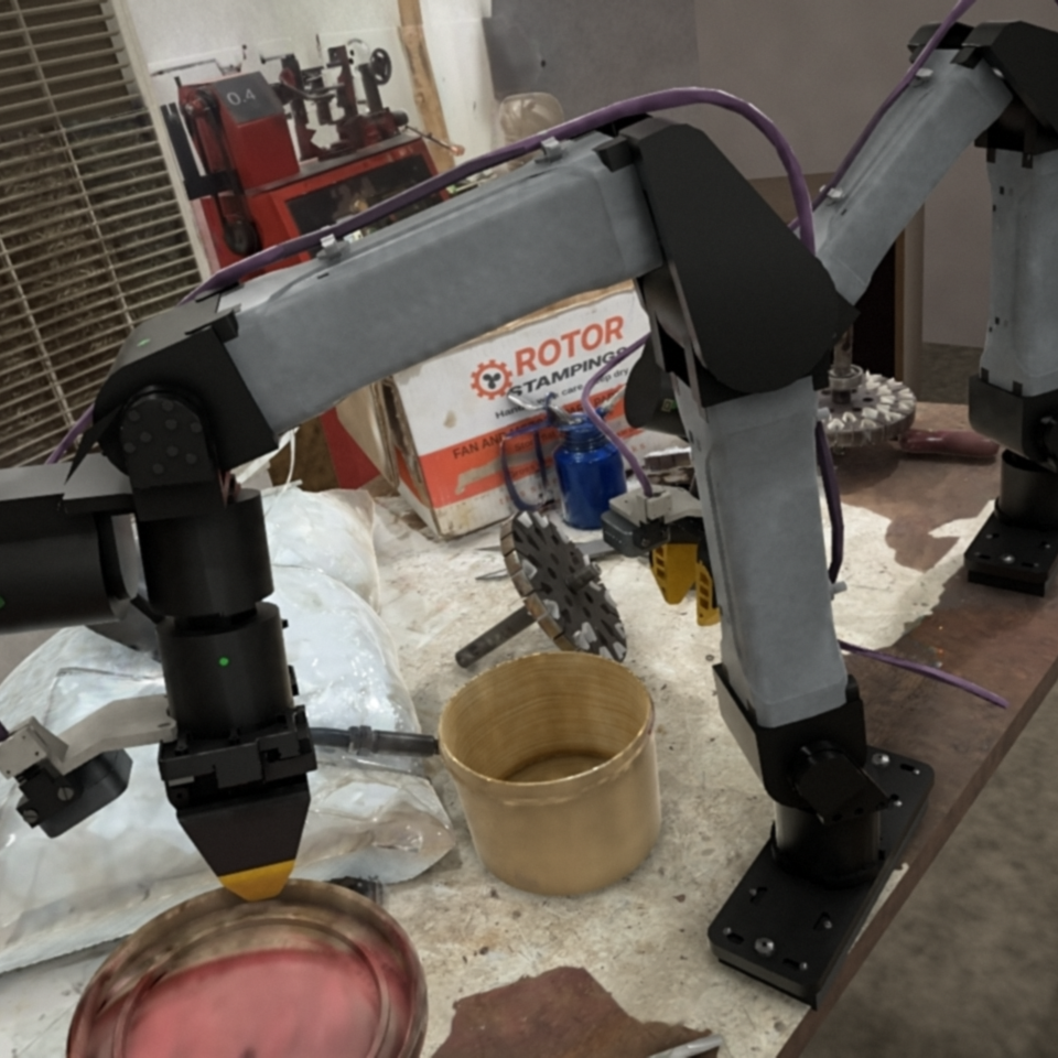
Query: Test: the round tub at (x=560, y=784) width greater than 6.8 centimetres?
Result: yes
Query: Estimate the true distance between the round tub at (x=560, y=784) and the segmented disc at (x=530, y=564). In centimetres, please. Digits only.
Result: 23.7
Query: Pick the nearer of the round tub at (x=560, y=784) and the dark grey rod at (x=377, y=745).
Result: round tub
